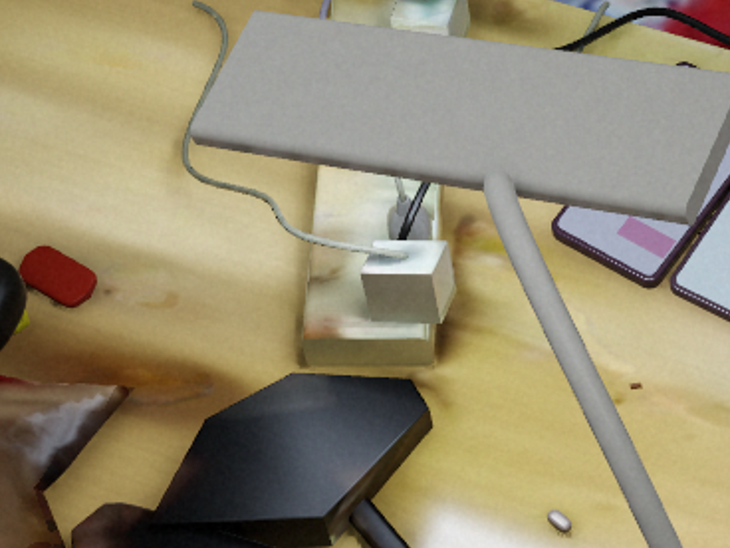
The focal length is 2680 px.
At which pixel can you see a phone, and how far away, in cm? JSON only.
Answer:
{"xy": [713, 273], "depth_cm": 162.8}

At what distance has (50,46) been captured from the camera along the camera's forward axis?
5.881ft

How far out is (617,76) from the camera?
4.060 ft

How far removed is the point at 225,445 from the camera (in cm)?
157.0

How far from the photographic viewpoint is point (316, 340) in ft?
5.29

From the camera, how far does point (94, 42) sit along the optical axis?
179.0cm

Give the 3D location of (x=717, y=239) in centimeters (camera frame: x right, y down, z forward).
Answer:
(21.6, -2.1, 164.0)

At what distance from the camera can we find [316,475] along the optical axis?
61.23 inches

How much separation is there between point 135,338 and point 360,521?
0.656 ft

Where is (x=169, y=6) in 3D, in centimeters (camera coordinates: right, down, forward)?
(-13.1, -17.9, 179.7)

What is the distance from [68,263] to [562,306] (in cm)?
60.1

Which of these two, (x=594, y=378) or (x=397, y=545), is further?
(x=397, y=545)

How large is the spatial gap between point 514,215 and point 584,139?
6.3 centimetres

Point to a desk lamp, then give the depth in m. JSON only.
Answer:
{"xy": [435, 128], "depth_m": 1.259}

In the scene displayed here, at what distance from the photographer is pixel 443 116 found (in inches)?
49.65

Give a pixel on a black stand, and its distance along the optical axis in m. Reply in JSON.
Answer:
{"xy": [300, 473], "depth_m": 1.557}

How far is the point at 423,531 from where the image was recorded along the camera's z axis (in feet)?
5.17

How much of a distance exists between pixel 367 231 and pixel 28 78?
0.28 meters

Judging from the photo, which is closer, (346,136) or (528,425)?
(346,136)

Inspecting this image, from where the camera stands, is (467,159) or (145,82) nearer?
(467,159)
